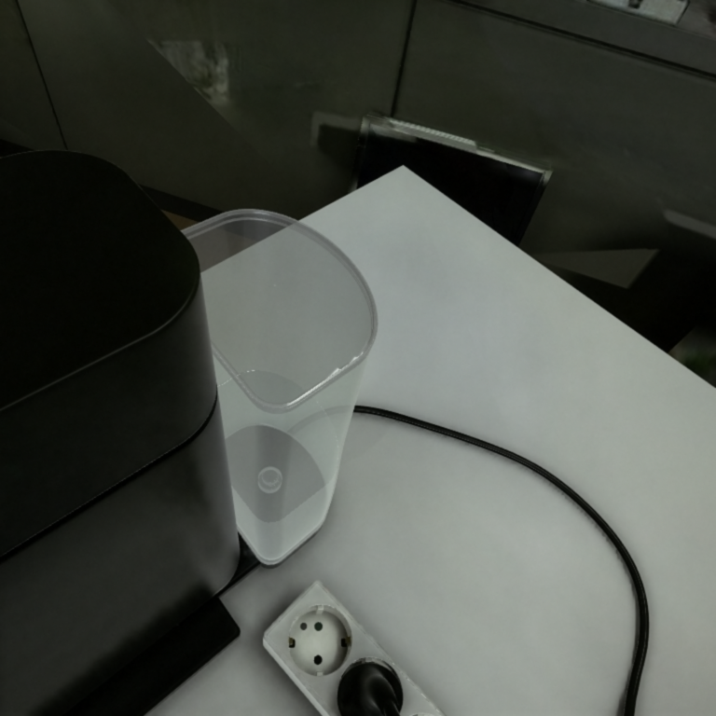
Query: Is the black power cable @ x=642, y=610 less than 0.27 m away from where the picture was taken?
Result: no
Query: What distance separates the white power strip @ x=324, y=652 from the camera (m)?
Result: Roughly 0.340 m.
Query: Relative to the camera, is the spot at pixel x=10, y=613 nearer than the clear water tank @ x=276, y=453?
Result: yes
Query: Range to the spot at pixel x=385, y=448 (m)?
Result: Its depth is about 0.453 m.
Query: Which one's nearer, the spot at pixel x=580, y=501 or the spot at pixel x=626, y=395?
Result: That's the spot at pixel x=580, y=501.
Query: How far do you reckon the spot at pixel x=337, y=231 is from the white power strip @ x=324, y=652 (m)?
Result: ~0.414 m
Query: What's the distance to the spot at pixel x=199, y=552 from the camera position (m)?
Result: The camera is 0.274 m from the spot at pixel x=199, y=552.
